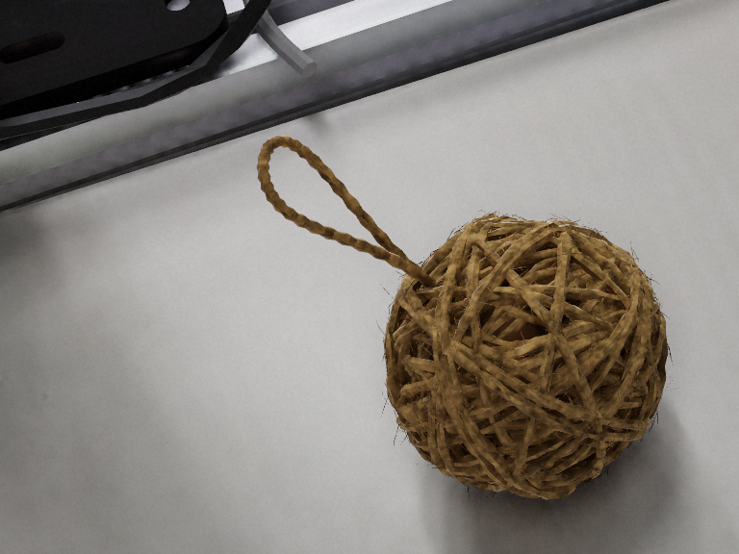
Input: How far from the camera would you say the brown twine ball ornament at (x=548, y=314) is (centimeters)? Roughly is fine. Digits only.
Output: 35
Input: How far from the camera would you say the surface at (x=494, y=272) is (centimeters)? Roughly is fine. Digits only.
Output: 36
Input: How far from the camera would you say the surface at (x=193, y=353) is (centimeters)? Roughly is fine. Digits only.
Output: 43
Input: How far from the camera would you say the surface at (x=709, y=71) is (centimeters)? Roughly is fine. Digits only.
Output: 45
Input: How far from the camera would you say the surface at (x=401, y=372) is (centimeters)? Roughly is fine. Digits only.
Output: 37
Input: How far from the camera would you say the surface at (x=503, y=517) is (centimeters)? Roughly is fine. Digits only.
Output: 39
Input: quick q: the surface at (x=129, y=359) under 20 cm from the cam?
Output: No.
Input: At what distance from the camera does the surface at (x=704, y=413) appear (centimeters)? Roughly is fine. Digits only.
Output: 39
